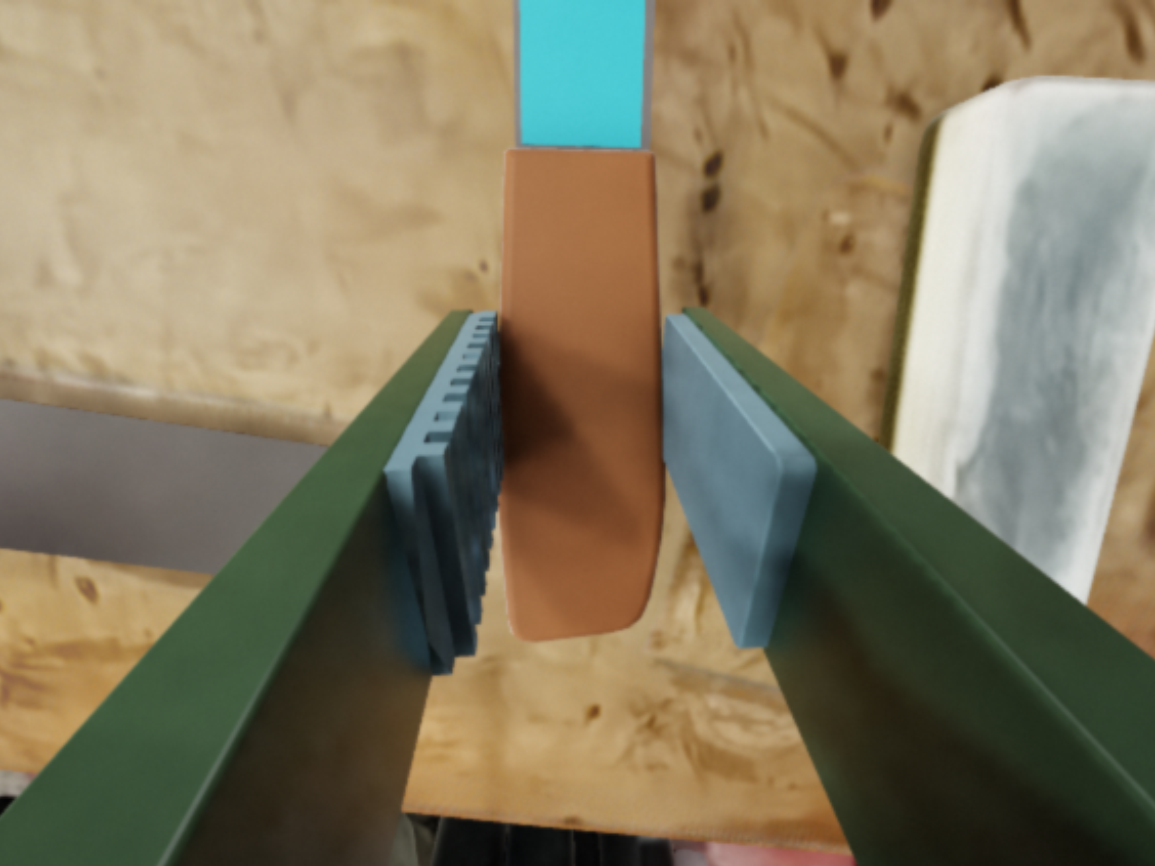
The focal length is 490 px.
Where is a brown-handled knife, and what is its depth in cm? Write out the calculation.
Position in the image: (558, 242)
Endpoints: (500, 321), (660, 321)
Size in pixels = 660 - 500 = 160 px
True size ≈ 2.5 cm
Depth = focal length · true size / size in pixels = 490 · 2.5 / 160 = 7.7 cm
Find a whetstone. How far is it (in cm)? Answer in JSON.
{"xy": [986, 342], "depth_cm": 14.5}
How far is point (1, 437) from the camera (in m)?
0.14
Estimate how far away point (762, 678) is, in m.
0.20
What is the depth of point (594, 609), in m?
0.09
